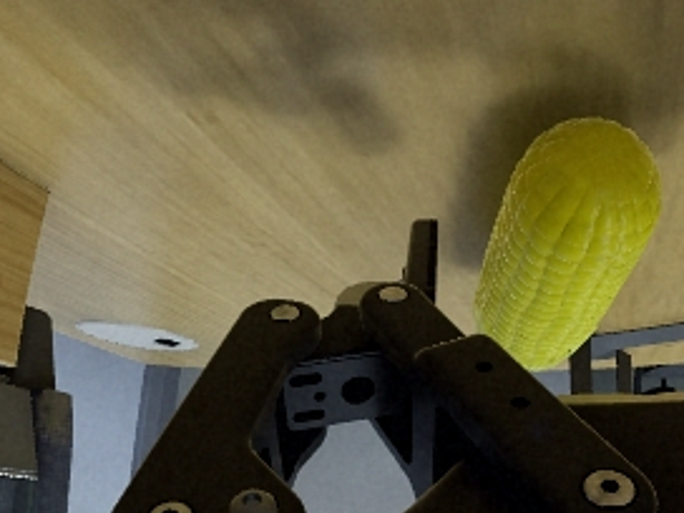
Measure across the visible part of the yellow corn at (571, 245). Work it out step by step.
Physical size ~ 3.6 cm
Edges: (500, 210), (628, 274)
Size in the image = sqrt((628 - 500)**2 + (274 - 210)**2) = 143 px
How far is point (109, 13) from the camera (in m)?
0.127
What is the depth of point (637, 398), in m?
0.096
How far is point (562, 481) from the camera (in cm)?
7.0
